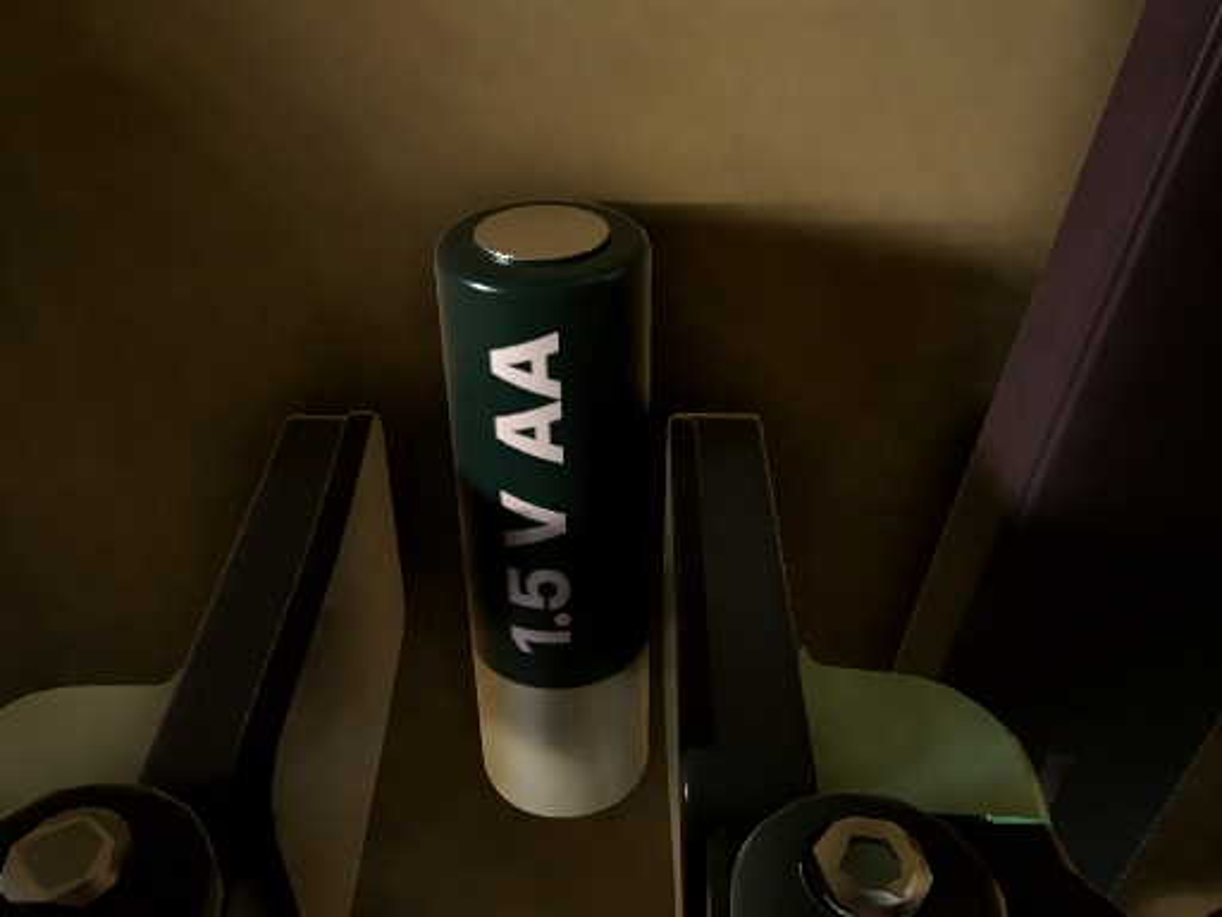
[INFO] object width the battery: 1.4 centimetres
